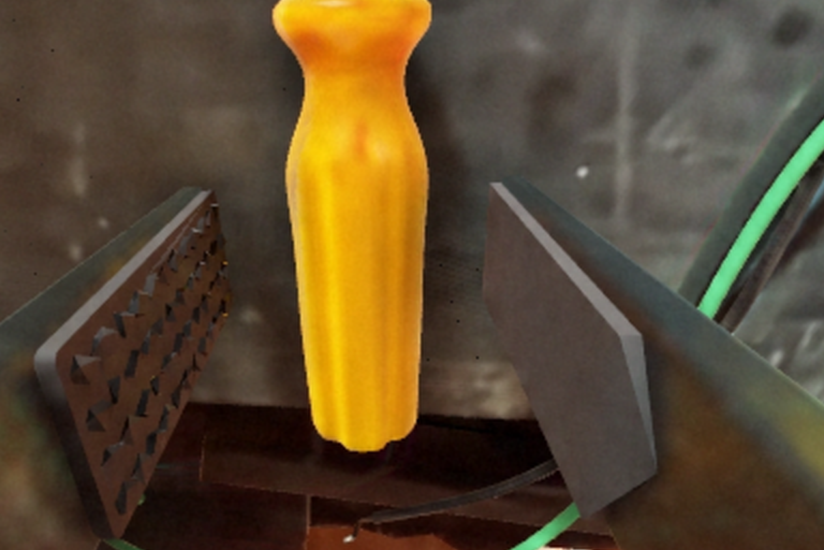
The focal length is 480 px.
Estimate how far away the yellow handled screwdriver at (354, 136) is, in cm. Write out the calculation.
Real size ≈ 2.0 cm
Opposite edges: (294, 136), (420, 136)
Apparent size = 420 − 294 = 126 px
Distance from the camera = focal length × real size / apparent size = 480 × 2.0 / 126 = 7.6 cm
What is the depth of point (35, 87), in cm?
9.1
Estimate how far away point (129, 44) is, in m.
0.088
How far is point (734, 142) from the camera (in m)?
0.095
